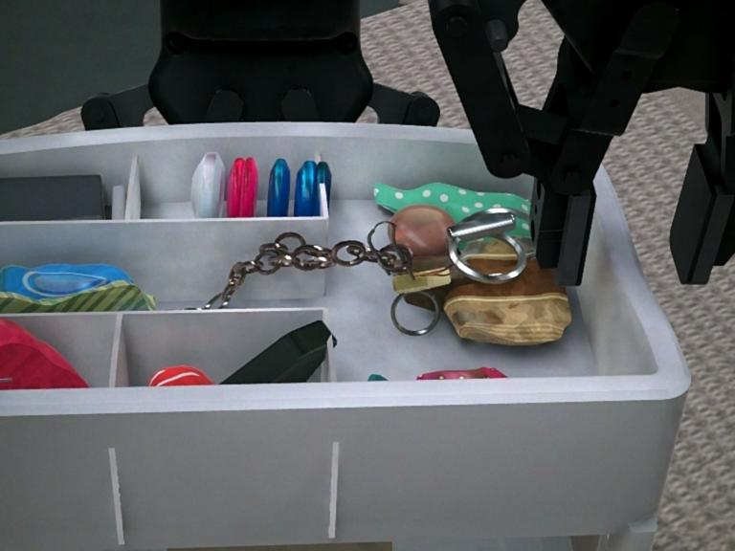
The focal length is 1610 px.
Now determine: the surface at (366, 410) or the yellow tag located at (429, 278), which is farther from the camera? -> I'd go with the yellow tag located at (429, 278).
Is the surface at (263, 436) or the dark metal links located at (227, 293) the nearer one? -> The surface at (263, 436) is closer.
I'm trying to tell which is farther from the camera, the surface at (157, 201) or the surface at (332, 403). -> The surface at (157, 201) is further away.
